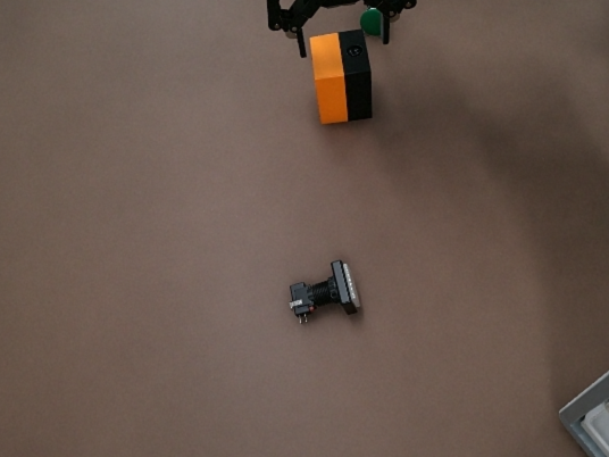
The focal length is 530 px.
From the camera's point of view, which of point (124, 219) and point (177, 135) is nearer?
point (124, 219)

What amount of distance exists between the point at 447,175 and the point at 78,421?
460 mm

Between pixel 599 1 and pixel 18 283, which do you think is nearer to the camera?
pixel 18 283

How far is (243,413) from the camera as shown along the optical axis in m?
0.495

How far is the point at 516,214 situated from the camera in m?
0.559

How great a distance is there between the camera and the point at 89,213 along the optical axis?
2.074 feet

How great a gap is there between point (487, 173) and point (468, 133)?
60mm

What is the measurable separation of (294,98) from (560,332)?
41.3 centimetres

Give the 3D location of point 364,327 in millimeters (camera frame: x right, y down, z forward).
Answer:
(59, 99, 520)

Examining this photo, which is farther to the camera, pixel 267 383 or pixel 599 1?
pixel 599 1

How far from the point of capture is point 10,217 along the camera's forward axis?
0.644m

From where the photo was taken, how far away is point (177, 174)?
2.112ft

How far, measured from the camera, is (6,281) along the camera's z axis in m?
0.600

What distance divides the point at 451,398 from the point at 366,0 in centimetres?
39.1

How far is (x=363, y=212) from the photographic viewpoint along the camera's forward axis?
1.918ft

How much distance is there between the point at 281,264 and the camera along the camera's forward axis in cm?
56.6

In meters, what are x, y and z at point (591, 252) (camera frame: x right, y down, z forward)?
(0.290, 0.025, 0.527)
